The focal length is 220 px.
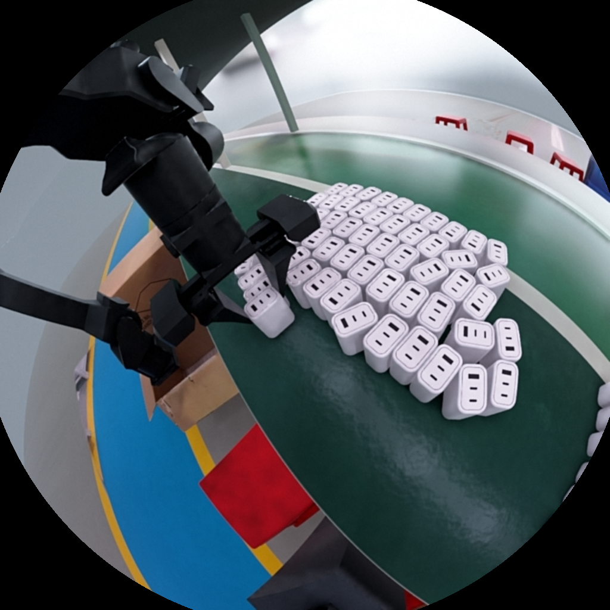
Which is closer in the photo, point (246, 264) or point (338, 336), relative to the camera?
point (338, 336)

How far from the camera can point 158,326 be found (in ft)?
0.534

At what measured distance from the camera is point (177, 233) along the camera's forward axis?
136 mm

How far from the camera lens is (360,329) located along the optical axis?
207mm

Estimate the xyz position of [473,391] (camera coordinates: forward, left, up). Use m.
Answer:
(0.141, -0.141, -0.072)

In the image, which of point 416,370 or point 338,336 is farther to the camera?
point 338,336

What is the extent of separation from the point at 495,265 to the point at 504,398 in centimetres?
15.2

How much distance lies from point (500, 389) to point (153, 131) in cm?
35.3

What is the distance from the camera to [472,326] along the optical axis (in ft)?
0.556

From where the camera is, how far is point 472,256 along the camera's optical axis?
20.9cm

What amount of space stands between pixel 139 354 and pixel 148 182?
0.248m

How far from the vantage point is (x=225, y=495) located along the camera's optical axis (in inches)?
15.93

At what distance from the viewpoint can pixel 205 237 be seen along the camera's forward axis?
0.146m

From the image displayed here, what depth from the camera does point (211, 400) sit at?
78.4 cm

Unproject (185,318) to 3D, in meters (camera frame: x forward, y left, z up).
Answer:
(0.170, 0.101, -0.012)

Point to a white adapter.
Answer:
(382,242)

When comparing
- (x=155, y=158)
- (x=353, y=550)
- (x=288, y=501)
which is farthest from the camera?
(x=288, y=501)

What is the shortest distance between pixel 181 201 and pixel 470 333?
0.257 meters
